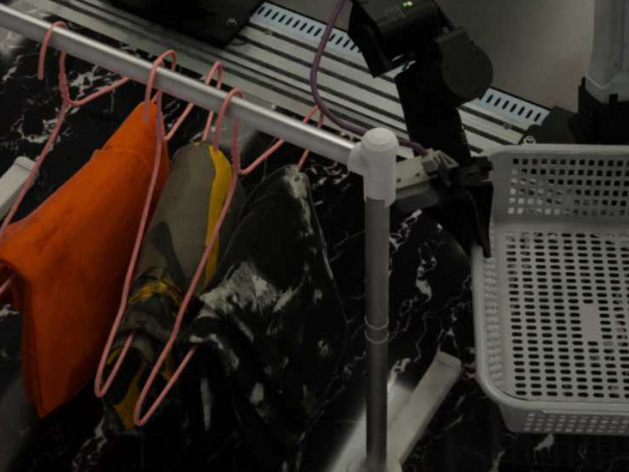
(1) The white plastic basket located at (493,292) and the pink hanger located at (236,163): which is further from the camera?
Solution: Probably the white plastic basket.
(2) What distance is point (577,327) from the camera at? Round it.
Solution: Maybe 162cm.
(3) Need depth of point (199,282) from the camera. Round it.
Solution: Depth: 145cm.
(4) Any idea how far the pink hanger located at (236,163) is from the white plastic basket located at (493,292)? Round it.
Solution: Around 41cm, point to point.
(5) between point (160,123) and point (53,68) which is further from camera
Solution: Point (53,68) is the more distant one.
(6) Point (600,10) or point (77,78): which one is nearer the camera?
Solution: Point (600,10) is nearer the lens.
